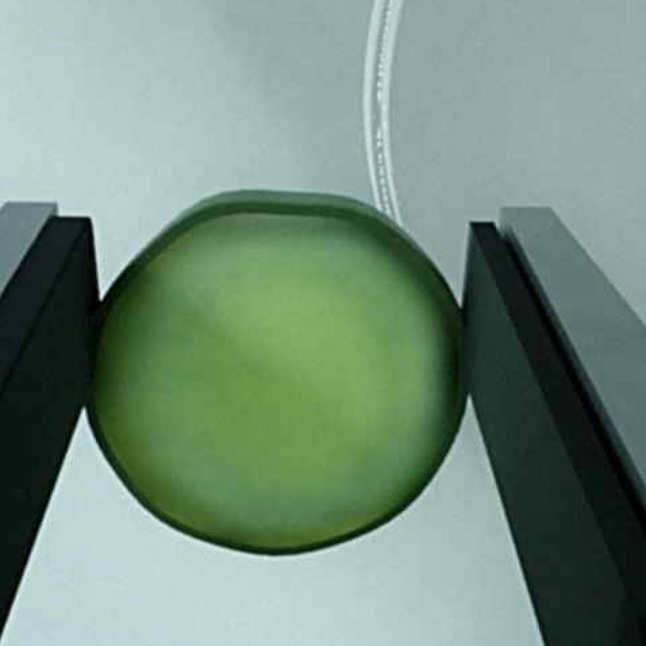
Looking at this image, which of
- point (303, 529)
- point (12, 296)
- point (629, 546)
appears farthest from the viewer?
point (303, 529)

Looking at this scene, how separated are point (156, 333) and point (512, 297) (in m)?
0.029

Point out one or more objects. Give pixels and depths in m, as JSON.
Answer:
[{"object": "green cucumber slice", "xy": [320, 434], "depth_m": 0.082}]

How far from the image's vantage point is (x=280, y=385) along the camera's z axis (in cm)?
8.0

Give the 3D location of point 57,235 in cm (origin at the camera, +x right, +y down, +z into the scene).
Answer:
(-2.0, -0.7, 7.4)

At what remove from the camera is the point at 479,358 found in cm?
7.4

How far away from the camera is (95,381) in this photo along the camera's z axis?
0.080 meters

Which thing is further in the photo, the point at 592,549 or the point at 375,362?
the point at 375,362

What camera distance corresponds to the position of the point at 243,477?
8.3cm

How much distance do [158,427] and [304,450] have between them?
0.012 m

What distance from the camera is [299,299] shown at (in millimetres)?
78

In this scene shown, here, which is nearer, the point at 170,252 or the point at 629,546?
the point at 629,546

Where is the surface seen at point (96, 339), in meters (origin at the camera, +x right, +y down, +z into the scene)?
(-0.018, 0.001, 0.078)

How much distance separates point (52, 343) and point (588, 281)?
0.120ft

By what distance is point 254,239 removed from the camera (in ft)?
0.251

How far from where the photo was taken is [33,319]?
0.203 ft

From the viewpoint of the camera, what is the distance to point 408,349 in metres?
0.080

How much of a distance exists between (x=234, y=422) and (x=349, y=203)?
2.0 centimetres
